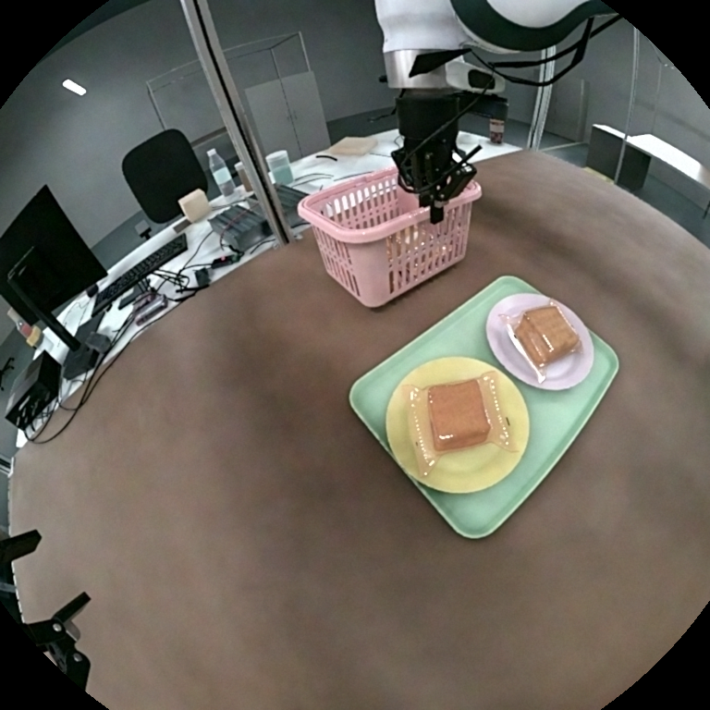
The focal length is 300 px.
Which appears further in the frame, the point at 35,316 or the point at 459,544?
the point at 35,316

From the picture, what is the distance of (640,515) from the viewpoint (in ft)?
0.737

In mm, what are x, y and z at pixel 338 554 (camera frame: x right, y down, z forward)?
(-19, 234, 296)

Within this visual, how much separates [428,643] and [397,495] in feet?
0.637

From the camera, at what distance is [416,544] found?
28.9cm

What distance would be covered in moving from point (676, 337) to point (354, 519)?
2.268 feet

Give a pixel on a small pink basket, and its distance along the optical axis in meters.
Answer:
(362,254), 0.388 meters

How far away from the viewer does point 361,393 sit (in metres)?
0.414

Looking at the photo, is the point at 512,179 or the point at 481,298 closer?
the point at 481,298

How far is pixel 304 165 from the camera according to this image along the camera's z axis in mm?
1094

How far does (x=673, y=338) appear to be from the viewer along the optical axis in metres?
0.348

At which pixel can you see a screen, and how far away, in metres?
[48,238], 0.432 metres

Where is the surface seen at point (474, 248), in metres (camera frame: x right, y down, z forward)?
(0.252, -0.225, 0.564)

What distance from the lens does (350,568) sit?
284 mm

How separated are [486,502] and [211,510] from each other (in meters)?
0.364

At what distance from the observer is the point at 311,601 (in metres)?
0.263

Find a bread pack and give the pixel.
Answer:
[445, 423]

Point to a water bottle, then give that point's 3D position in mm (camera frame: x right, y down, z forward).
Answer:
(226, 180), at (-481, -655, 914)

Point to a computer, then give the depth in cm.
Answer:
(44,368), 54.7 cm

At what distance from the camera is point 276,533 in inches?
12.55

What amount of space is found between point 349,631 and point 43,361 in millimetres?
1045

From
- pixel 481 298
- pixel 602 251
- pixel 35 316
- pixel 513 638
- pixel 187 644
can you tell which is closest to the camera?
pixel 513 638
